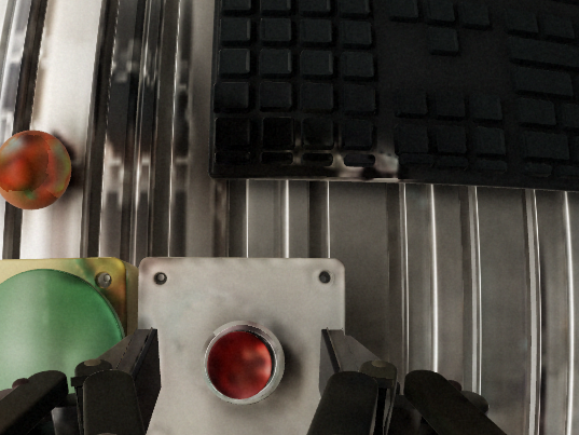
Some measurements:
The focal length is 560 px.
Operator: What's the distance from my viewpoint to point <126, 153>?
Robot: Around 284 mm.
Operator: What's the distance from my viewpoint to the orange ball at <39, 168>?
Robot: Around 242 mm.
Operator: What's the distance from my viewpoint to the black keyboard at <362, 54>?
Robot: Around 277 mm.
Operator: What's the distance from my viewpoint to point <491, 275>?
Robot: Around 283 mm.
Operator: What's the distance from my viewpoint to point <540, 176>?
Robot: Around 276 mm.
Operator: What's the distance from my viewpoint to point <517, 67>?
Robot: Around 281 mm.
